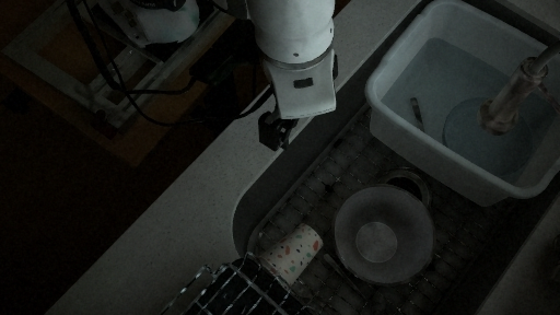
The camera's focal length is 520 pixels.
dist the grey bowl at (383, 252) to the wire sink grid at (337, 144)	9.8 in.
distance between the white speckled cup at (283, 253) and the tap spout at (502, 113)	18.2 in.
line length the surface at (6, 237) to the surface at (555, 90)	66.8 in.
more remote of the wire sink grid at (337, 144) and the tap spout at (502, 113)	The wire sink grid.
